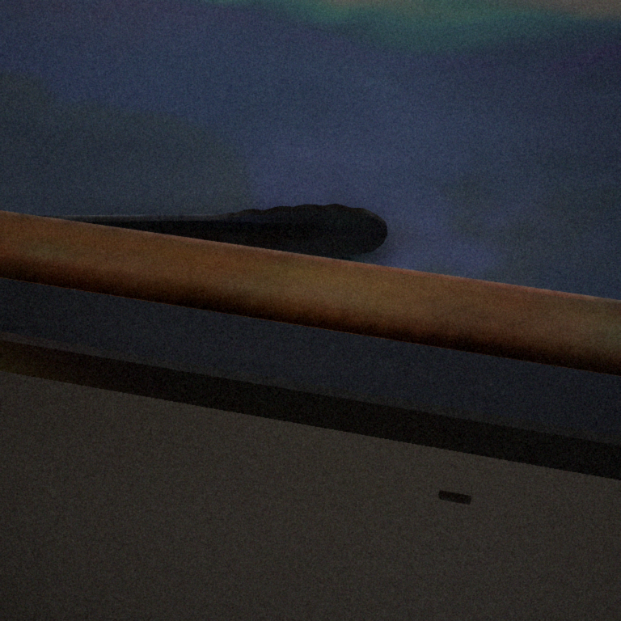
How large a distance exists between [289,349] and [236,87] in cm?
45.8

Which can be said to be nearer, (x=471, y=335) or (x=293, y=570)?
(x=471, y=335)

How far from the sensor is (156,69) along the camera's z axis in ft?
3.458

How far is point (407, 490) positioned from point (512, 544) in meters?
0.037

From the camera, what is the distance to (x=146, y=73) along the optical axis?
1053 millimetres

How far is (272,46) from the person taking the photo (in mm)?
1051

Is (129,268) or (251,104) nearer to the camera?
(129,268)

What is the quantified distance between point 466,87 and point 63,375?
1.424 ft

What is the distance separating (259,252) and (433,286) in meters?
0.059

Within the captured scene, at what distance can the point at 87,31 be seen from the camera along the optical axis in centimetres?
108.3

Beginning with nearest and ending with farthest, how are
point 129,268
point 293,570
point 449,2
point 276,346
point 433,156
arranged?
point 276,346 → point 129,268 → point 293,570 → point 433,156 → point 449,2

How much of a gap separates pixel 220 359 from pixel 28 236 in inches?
3.68

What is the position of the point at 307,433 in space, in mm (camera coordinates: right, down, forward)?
(-1, 37, 616)

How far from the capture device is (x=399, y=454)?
1.997ft

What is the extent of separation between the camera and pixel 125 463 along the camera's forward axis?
66.5cm

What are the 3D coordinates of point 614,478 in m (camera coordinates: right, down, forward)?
(0.085, 0.047, 0.568)

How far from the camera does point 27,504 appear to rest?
2.319 ft

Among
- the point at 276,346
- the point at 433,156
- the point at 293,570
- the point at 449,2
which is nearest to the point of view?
the point at 276,346

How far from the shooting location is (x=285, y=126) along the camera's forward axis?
101.0 cm

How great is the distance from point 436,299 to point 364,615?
0.441 ft

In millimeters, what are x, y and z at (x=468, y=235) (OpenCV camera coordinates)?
(73, -35, 941)

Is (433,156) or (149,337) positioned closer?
(149,337)

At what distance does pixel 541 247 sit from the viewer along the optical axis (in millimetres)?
929
